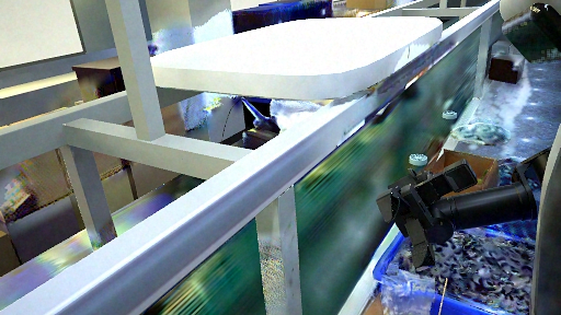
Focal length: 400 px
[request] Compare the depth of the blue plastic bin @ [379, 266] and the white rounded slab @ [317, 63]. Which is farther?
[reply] the blue plastic bin
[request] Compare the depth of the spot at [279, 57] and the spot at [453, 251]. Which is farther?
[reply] the spot at [453, 251]
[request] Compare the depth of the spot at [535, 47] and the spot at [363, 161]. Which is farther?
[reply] the spot at [363, 161]
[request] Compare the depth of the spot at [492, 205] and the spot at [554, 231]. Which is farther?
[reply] the spot at [492, 205]
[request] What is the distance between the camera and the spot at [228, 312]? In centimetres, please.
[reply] 91.5 cm
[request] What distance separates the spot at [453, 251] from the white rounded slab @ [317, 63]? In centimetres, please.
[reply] 57.3 cm
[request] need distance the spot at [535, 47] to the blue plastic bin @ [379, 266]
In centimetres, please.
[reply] 63.0 cm
